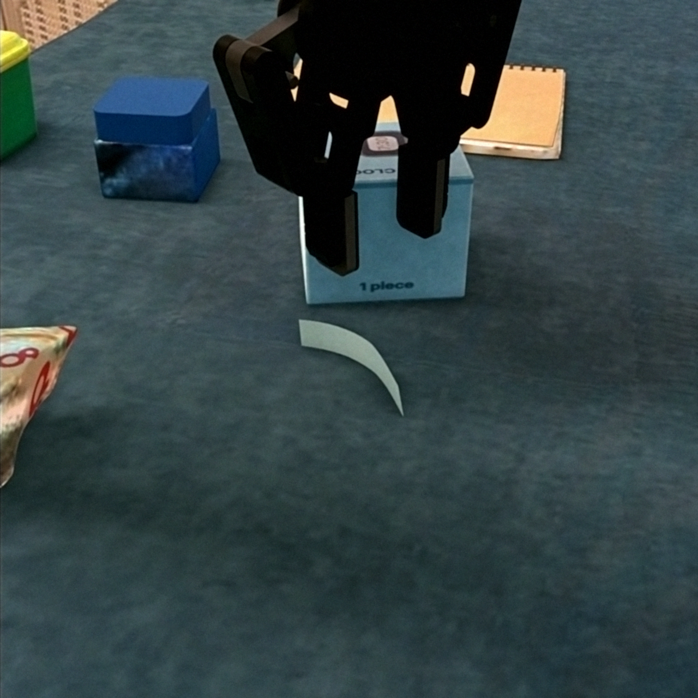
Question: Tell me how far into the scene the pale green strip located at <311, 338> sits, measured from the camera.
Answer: 47 cm or so.

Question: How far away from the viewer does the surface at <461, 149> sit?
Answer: It's roughly 49 cm from the lens.

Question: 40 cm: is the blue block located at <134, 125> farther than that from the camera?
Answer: Yes.

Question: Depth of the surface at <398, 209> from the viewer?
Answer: 43 cm, roughly.

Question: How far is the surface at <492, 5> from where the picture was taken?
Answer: About 39 cm from the camera.

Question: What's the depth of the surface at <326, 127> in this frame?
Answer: Depth: 36 cm.

